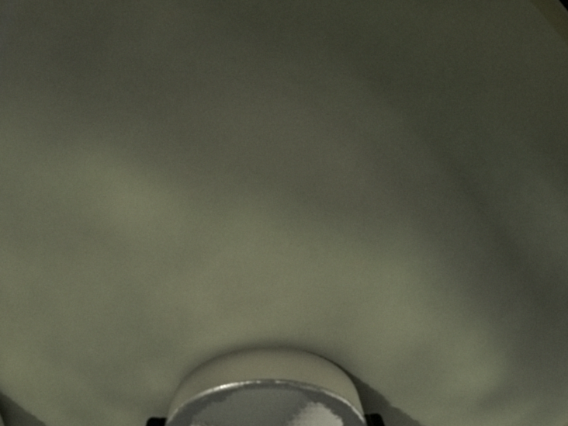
Estimate the camera's range to the spot at pixel (126, 121). Round it.
Answer:
0.08 m
Checking: how far is the spot at pixel (126, 121) from the spot at pixel (196, 177)? Round it.
Answer:
0.02 m
How far back from the lens is the spot at pixel (213, 19)? Round it.
Answer:
0.07 m
Estimate the camera's range to the spot at pixel (463, 287). Round it.
Answer:
0.10 m
In this picture, how far from the camera is the spot at pixel (143, 223)? Round it.
Answer:
0.09 m
Distance of the spot at pixel (205, 373) relative to the spot at pixel (143, 223)? Round it.
Answer:
0.05 m
Can you tell how far the spot at pixel (196, 177) is from the camera? Round it.
Answer:
0.08 m
